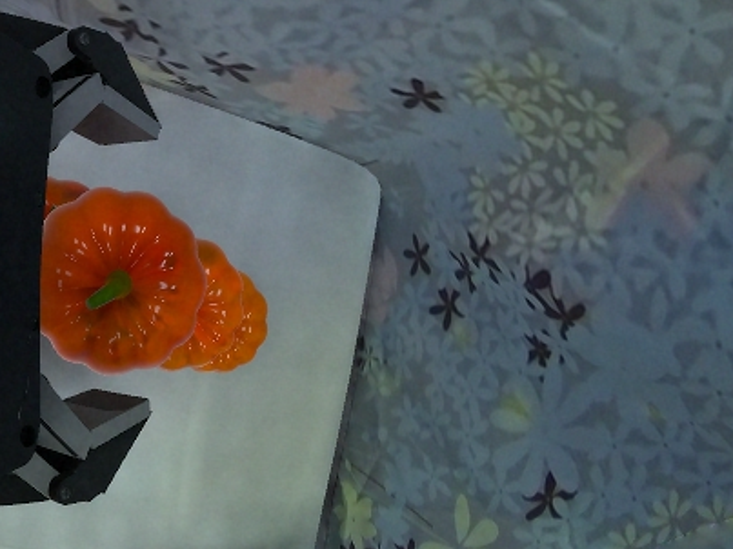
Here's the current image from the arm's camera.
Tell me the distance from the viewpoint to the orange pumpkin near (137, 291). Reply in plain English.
Approximately 153 mm.

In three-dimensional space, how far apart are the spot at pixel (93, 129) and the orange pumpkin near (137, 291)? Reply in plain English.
About 68 mm.

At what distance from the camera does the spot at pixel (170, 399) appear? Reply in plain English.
317 mm, roughly.

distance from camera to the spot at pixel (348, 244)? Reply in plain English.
I'd say 424 mm.

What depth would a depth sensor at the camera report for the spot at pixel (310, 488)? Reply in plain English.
Close to 395 mm.

